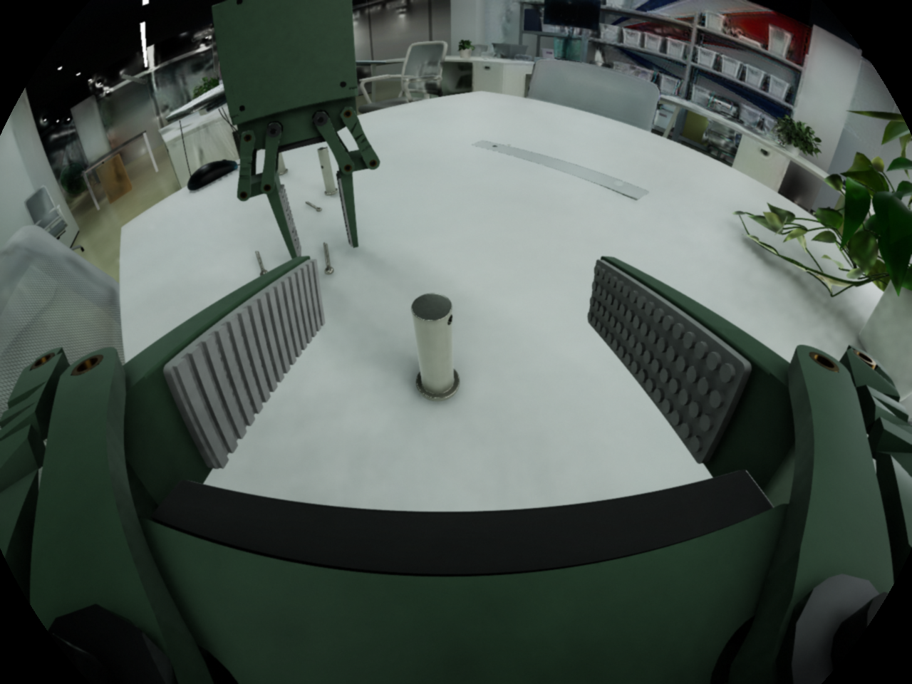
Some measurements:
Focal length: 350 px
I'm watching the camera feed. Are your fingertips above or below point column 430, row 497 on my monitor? Above
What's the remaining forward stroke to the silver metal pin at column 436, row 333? 1.3 inches
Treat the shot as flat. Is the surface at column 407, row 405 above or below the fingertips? Below
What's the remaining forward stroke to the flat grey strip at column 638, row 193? 13.5 inches
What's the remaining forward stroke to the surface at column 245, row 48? 3.6 inches
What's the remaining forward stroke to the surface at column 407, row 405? 1.9 inches
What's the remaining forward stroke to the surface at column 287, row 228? 6.1 inches
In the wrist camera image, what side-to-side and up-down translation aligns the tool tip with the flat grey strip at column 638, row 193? Right by 10.4 inches, up by 1.5 inches
